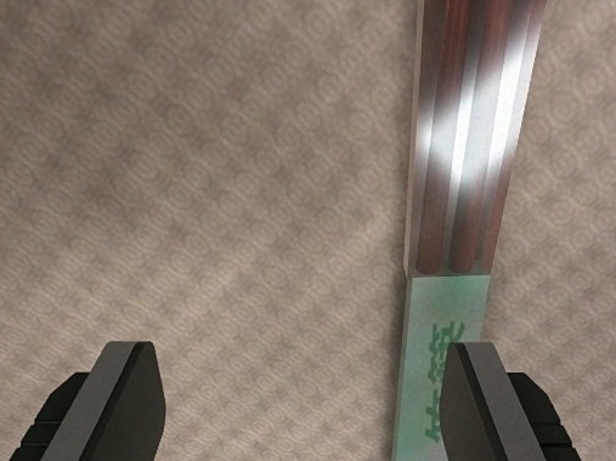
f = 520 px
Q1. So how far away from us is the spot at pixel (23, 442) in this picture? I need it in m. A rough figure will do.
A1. Roughly 0.08 metres from the viewpoint.

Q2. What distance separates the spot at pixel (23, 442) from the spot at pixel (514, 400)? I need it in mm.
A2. About 73 millimetres apart.

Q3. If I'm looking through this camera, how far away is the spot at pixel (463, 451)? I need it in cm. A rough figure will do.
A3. About 8 centimetres.

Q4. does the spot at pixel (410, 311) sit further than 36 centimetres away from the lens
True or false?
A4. false

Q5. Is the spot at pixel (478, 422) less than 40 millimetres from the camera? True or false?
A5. false

